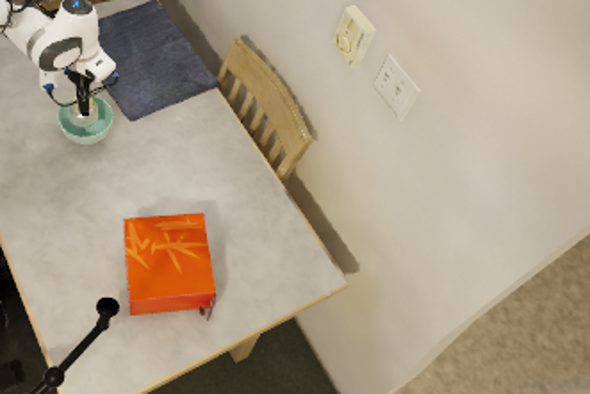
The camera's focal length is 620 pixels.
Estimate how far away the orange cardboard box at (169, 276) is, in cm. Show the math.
Physical span: about 23.0 cm
Edge pixels: (165, 215), (172, 311)
Apparent span = sqrt((172 - 165)^2 + (311 - 215)^2) = 96 px
Depth = focal length * physical span / apparent span = 620 * 23.0 / 96 = 148.5 cm
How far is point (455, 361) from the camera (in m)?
2.32
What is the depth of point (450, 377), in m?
2.28
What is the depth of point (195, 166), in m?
1.75
